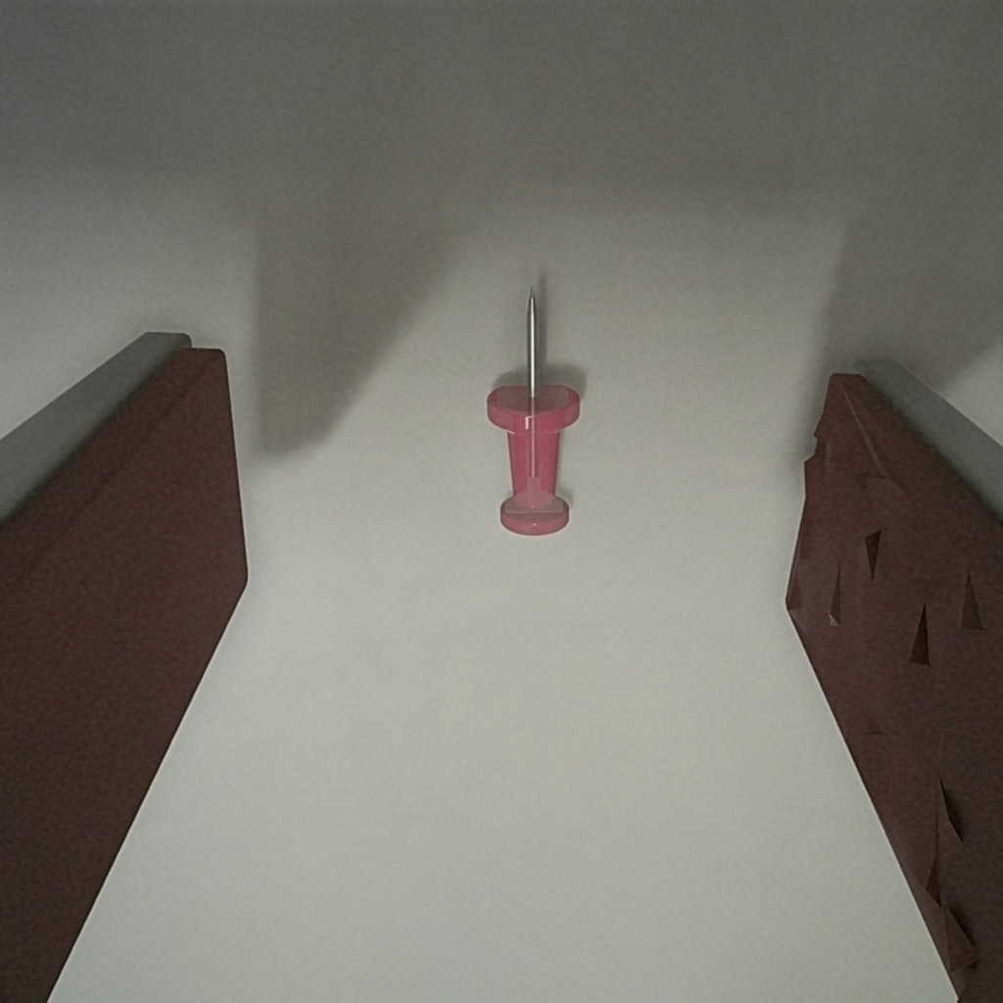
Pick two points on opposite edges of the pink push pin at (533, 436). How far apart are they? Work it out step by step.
Real size ≈ 2.3 cm
Edges: (533, 289), (533, 535)
Size in pixels = 535 − 289 = 246 px
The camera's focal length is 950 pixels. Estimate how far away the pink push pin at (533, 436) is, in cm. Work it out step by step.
Depth = focal length × real size / size in pixels = 950 × 2.3 / 246 = 8.9 cm
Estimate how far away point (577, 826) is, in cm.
11.1
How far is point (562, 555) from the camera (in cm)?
9.9
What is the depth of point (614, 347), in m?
0.091
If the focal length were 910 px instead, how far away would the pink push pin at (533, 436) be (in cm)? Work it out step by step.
Depth = focal length × real size / size in pixels = 910 × 2.3 / 246 = 8.5 cm
